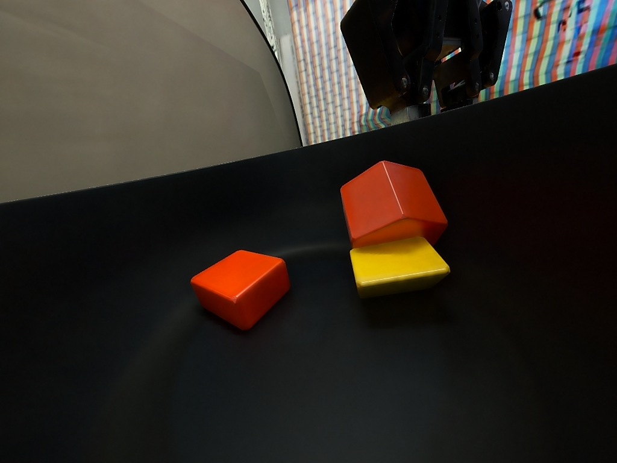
Q1. depth from camera for the yellow block @ (x=420, y=263)
Tell me briefly.
A1. Along the camera's viewing axis, the yellow block @ (x=420, y=263) is 6.2 centimetres out.

Q2. Looking at this photo, what's the depth of the red block @ (x=246, y=278)? Tell me briefly.
A2. The red block @ (x=246, y=278) has a depth from the camera of 7.9 centimetres.

Q3. Let me know the depth of the spot at pixel (x=384, y=138). Tell me briefly.
A3. From where the picture was taken, the spot at pixel (x=384, y=138) is about 10.7 centimetres away.

